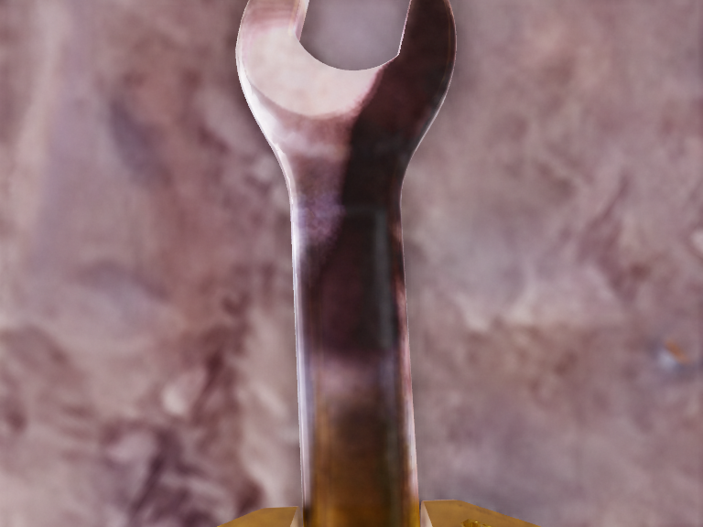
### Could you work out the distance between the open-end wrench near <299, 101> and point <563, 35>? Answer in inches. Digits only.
2.0

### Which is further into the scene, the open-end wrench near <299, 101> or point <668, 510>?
point <668, 510>

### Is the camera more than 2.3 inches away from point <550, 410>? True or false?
true

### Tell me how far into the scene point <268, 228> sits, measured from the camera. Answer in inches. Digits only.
4.9

